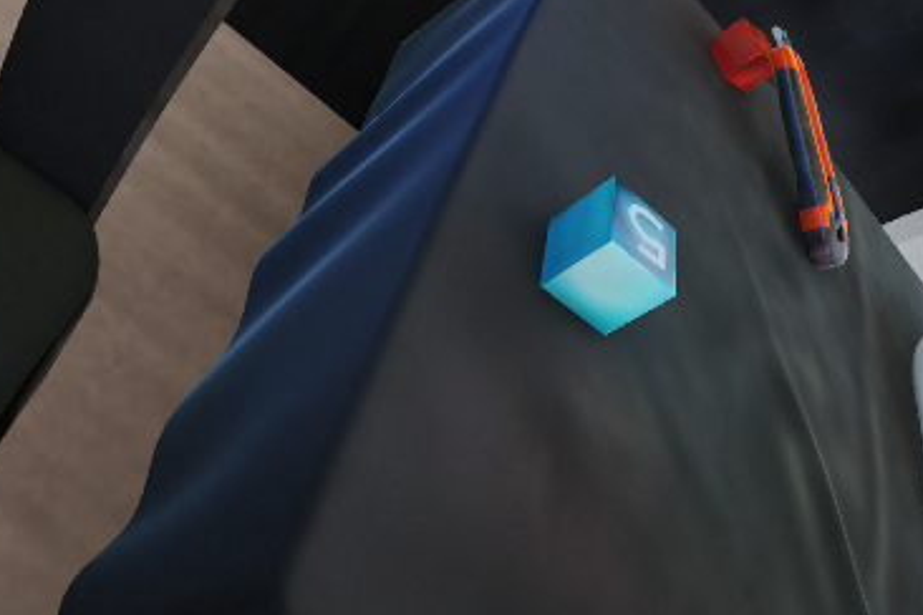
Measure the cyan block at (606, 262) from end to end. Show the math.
Physical span ≈ 4.1 cm
Opposite edges: (567, 306), (654, 211)
Span in the image = √((654 - 567)² + (306 - 211)²) = 129 px
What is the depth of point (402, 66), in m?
0.547
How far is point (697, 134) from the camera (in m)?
0.393
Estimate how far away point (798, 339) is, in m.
0.365
